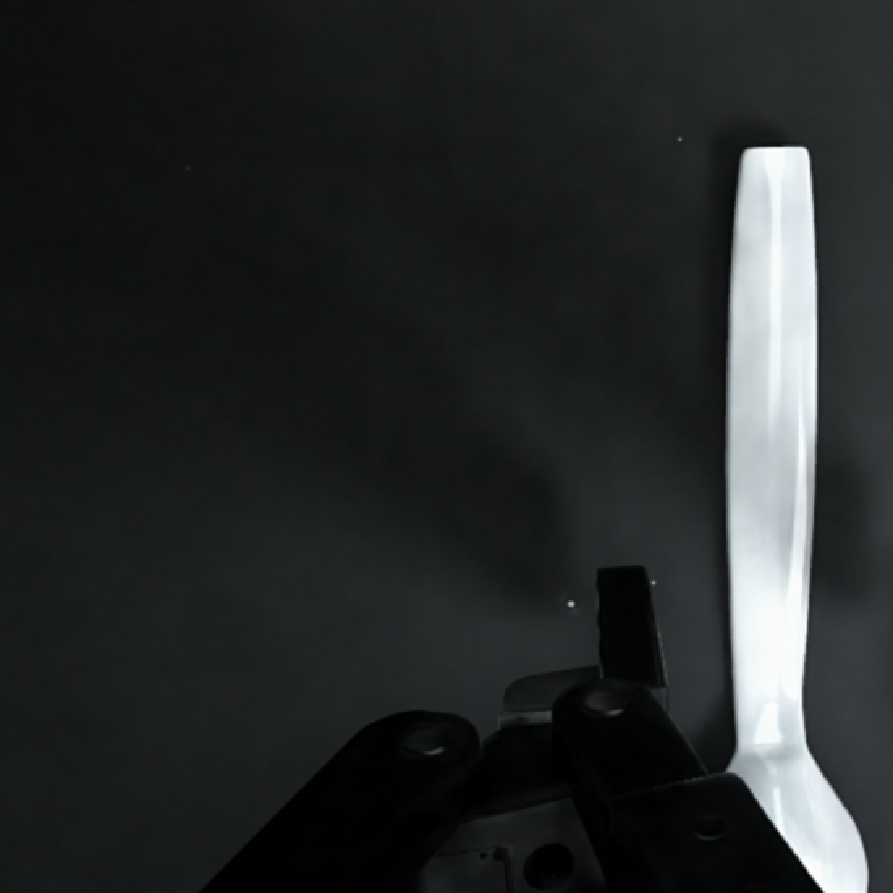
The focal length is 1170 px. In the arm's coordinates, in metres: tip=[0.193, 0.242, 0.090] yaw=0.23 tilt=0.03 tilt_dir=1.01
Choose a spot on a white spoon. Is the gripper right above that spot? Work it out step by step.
White spoon: at (778, 489)
Spot straight below the gripper: (769, 601)
Error right in the image ≈ 0.001 m
Error up in the image ≈ 0.018 m
Image right, in the arm's axes = (cos(yaw), sin(yaw)) = (cos(0.23), sin(0.23)) = (0.974, 0.228)
Image up, in the arm's axes = (-sin(yaw), cos(yaw)) = (-0.228, 0.974)
Move = error right × image right + error up × image up = 0.001 × (0.974, 0.228) + 0.018 × (-0.228, 0.974) = (-0.003, 0.018) m
Target = tip + move = (0.193, 0.242) + (-0.003, 0.018) = (0.190, 0.260) m
Length of the move = √((-0.003)² + 0.018²) = 0.018 m
Lined up (within 0.02 m)? 0.018 < 0.02, so yes
